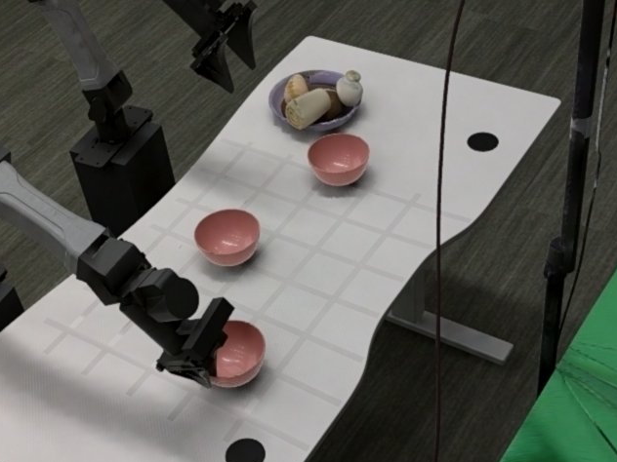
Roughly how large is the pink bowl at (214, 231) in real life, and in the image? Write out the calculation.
Real span ~ 11.9 cm
Edge pixels: (194, 237), (259, 237)
Span in pixels = 259 - 194 = 65 px
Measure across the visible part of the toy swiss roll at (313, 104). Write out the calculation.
Real span ~ 9.2 cm
Edge pixels: (288, 119), (328, 96)
Span in pixels = sqrt((328 - 288)**2 + (119 - 96)**2) = 46 px
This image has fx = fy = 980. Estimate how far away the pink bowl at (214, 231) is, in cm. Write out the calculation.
Depth = focal length * real span / span in pixels = 980 * 11.9 / 65 = 179.4 cm
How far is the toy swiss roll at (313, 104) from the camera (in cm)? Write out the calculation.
Depth = focal length * real span / span in pixels = 980 * 9.2 / 46 = 196.0 cm
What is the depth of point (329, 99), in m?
1.918
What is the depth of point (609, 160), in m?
2.857
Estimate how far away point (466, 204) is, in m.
1.769
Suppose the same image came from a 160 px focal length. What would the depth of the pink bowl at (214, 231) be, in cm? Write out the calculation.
Depth = focal length * real span / span in pixels = 160 * 11.9 / 65 = 29.3 cm
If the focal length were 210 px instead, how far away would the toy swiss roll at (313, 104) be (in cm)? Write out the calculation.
Depth = focal length * real span / span in pixels = 210 * 9.2 / 46 = 42.0 cm
